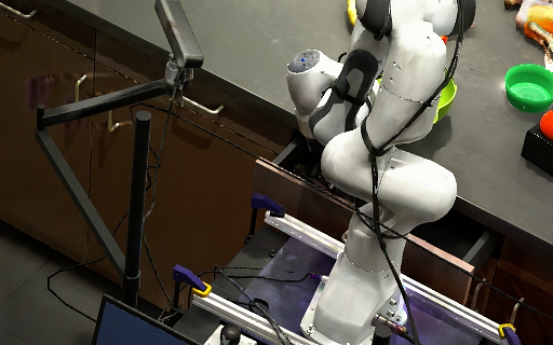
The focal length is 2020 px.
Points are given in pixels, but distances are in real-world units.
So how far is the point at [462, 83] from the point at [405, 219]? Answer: 0.73 m
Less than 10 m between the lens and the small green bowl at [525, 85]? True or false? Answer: true
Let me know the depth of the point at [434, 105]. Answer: 3.57 m
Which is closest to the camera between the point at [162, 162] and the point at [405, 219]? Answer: the point at [405, 219]
